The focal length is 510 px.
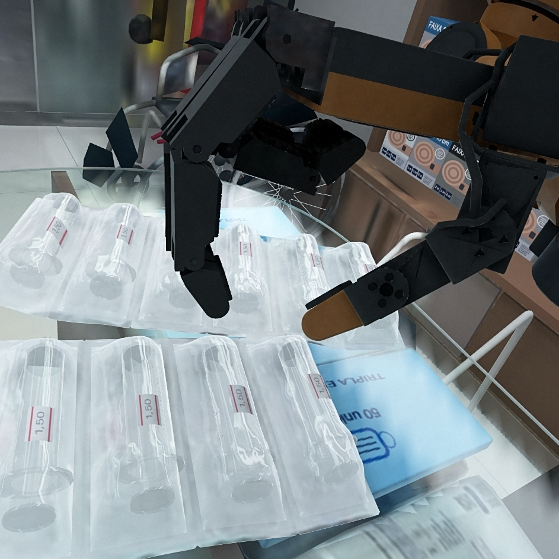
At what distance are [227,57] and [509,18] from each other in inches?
17.01

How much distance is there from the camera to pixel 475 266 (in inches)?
8.01

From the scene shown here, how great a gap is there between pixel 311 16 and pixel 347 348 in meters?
0.240

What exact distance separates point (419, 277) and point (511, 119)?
0.072 meters

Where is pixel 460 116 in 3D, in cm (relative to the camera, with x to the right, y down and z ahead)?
(8.0, -7.2, 22.6)

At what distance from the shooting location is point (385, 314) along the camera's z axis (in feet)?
0.727

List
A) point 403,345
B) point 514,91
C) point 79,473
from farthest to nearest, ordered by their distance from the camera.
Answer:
point 403,345 → point 79,473 → point 514,91

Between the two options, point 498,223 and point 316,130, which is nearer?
point 498,223

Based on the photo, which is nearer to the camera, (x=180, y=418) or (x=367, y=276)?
(x=367, y=276)

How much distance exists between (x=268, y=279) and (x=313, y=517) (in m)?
0.206

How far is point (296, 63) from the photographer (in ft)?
0.686

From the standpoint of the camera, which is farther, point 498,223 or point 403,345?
point 403,345

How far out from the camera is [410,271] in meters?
0.220

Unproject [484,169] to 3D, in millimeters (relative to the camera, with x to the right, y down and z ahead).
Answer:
(81, -44, 202)

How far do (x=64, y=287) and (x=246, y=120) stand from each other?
218 millimetres

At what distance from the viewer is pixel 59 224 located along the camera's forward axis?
1.267 ft

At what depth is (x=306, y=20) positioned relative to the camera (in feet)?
0.665

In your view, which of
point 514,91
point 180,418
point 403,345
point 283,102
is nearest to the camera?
point 514,91

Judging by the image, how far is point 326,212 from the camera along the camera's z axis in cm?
218.1

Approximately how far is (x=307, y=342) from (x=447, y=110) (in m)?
0.199

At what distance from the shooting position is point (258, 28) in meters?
0.211

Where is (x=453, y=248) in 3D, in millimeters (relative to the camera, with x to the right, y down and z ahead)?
(70, -12, 206)

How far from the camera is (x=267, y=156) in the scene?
0.927 ft
